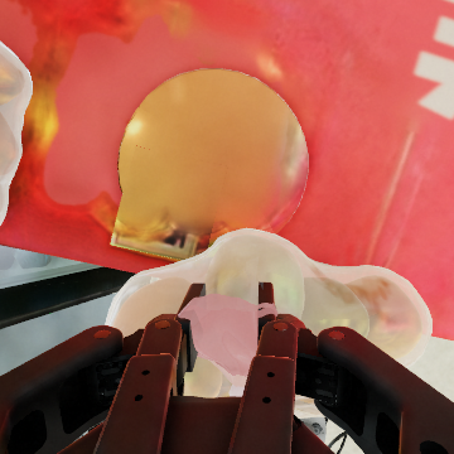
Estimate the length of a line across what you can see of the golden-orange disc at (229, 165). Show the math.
Actual size ≈ 16.0 cm
Edges: (118, 157), (308, 172)
Size in pixels = √((308 - 118)² + (172 - 157)²) = 191 px
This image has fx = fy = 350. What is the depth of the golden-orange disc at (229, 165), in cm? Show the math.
Depth = focal length × actual size / size in pixels = 350 × 16.0 / 191 = 29.3 cm
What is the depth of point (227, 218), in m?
0.305
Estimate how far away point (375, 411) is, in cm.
9.4
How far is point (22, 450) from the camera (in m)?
0.094
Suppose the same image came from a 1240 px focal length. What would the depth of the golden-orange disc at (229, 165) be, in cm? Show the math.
Depth = focal length × actual size / size in pixels = 1240 × 16.0 / 191 = 103.9 cm
